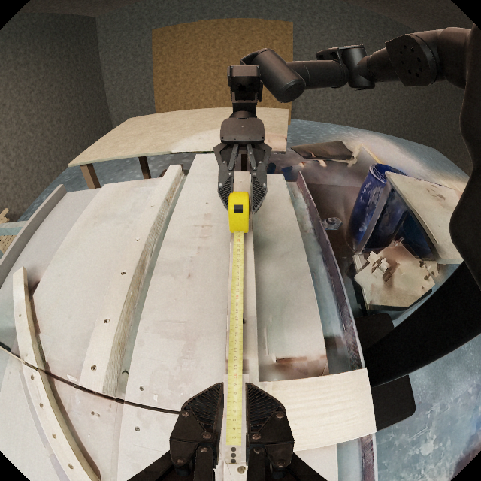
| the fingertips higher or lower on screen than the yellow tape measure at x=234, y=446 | higher |
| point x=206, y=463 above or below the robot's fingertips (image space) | below |
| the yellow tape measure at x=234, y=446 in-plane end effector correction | left: 0 cm; down: 8 cm |
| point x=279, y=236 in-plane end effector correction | right: 8 cm; up: 16 cm |
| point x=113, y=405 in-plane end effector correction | left: 16 cm; down: 9 cm |
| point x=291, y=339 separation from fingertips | 15 cm |
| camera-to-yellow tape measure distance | 15 cm |
